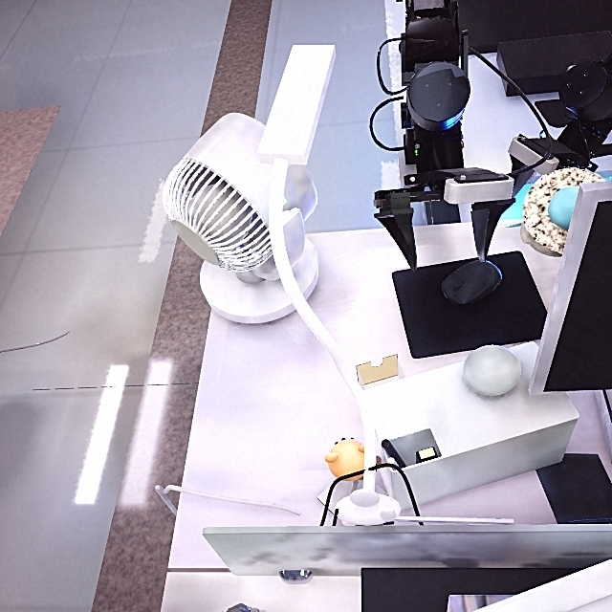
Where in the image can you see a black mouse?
(468,290)

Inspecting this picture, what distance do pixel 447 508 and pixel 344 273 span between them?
0.428m

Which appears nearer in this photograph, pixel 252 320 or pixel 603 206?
pixel 603 206

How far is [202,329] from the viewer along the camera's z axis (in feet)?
6.636

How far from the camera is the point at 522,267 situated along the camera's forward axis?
3.404 feet

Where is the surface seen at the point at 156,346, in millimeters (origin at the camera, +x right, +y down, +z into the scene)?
(-469, 127, 2006)

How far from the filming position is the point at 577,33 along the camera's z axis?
1.395 metres

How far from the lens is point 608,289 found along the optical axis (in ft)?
1.818

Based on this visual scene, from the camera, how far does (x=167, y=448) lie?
1778 mm

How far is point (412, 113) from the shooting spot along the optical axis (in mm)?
686

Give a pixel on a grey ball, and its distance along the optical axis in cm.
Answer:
[484, 361], 75.4 cm

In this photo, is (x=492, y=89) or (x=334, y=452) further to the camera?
(x=492, y=89)

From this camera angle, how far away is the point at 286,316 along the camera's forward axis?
1.048m

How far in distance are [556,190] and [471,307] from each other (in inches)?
17.89

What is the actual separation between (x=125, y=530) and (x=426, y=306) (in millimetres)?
1078

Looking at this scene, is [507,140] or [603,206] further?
[507,140]

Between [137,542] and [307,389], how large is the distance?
3.037 ft

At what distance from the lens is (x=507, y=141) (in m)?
1.241

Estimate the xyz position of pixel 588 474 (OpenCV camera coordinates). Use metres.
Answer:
(0.361, 0.215, 0.816)
